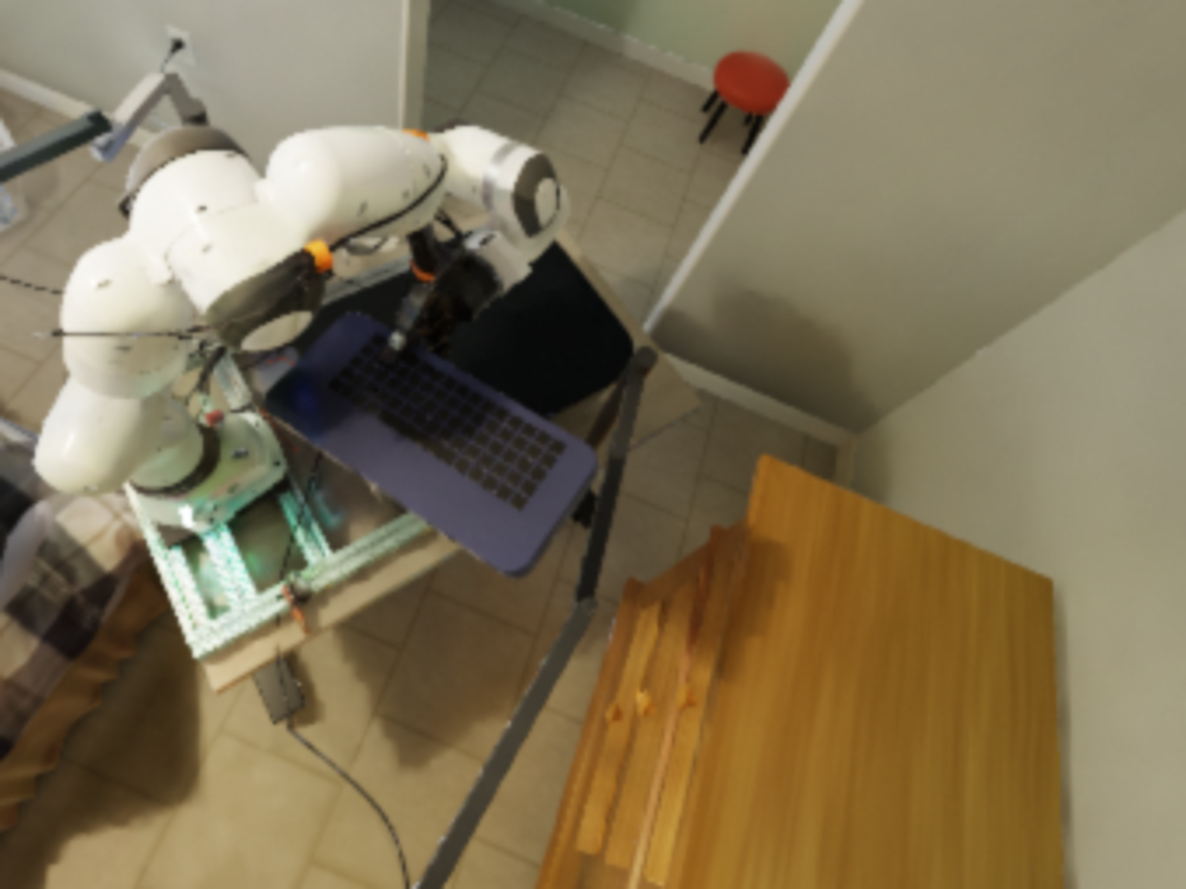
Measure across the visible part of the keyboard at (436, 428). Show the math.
Real size ≈ 16.8 cm
Edge pixels: (390, 496), (472, 377)
Apparent size = √((472 − 390)² + (496 − 377)²) = 145 px
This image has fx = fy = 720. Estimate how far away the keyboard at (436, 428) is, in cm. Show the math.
Depth = focal length × real size ÷ apparent size = 720 × 16.8 ÷ 145 = 83.4 cm
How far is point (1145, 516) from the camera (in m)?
1.147
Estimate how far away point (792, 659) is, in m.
1.082
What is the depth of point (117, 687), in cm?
165.0
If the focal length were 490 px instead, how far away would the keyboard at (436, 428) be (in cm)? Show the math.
Depth = focal length × real size ÷ apparent size = 490 × 16.8 ÷ 145 = 56.8 cm
